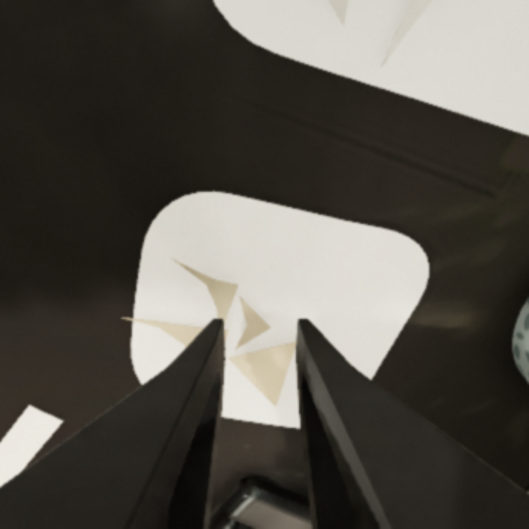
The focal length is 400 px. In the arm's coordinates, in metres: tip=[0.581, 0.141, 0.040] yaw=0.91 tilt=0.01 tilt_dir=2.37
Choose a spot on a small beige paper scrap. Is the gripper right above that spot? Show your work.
Small beige paper scrap: pixel (250, 331)
Going straight down, the gripper lands at: (260, 309)
Offset right in the picture ≈ -0.002 m
Offset up in the picture ≈ -0.007 m
Picture right, in the arm's axes = (cos(yaw), sin(yaw)) = (cos(0.91), sin(0.91)) = (0.614, 0.790)
Picture up, in the arm's axes = (-sin(yaw), cos(yaw)) = (-0.790, 0.614)
Move = offset right × picture right + offset up × picture up = -0.002 × (0.614, 0.790) + (-0.007) × (-0.790, 0.614) = (0.004, -0.006) m
Goal = tip + move = (0.581, 0.141) + (0.004, -0.006) = (0.585, 0.135) m
Length of the move = √(0.004² + (-0.006)²) = 0.007 m
Lined up (within 0.02 m)? 0.007 < 0.02, so yes
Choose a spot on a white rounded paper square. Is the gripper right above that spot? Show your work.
White rounded paper square: pixel (272, 259)
Going straight down, the gripper lands at: (260, 309)
Offset right in the picture ≈ 0.004 m
Offset up in the picture ≈ 0.018 m
Picture right, in the arm's axes = (cos(yaw), sin(yaw)) = (cos(0.91), sin(0.91)) = (0.614, 0.790)
Picture up, in the arm's axes = (-sin(yaw), cos(yaw)) = (-0.790, 0.614)
Move = offset right × picture right + offset up × picture up = 0.004 × (0.614, 0.790) + 0.018 × (-0.790, 0.614) = (-0.012, 0.014) m
Goal = tip + move = (0.581, 0.141) + (-0.012, 0.014) = (0.569, 0.155) m
Length of the move = √((-0.012)² + 0.014²) = 0.018 m
Lined up (within 0.02 m)? 0.018 < 0.02, so yes
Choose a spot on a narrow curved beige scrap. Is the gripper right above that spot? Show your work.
Narrow curved beige scrap: pixel (216, 289)
Going straight down, the gripper lands at: (260, 309)
Offset right in the picture ≈ -0.013 m
Offset up in the picture ≈ 0.010 m
Picture right, in the arm's axes = (cos(yaw), sin(yaw)) = (cos(0.91), sin(0.91)) = (0.614, 0.790)
Picture up, in the arm's axes = (-sin(yaw), cos(yaw)) = (-0.790, 0.614)
Move = offset right × picture right + offset up × picture up = -0.013 × (0.614, 0.790) + 0.010 × (-0.790, 0.614) = (-0.016, -0.004) m
Goal = tip + move = (0.581, 0.141) + (-0.016, -0.004) = (0.565, 0.137) m
Length of the move = √((-0.016)² + (-0.004)²) = 0.016 m
Lined up (within 0.02 m)? 0.016 < 0.02, so yes
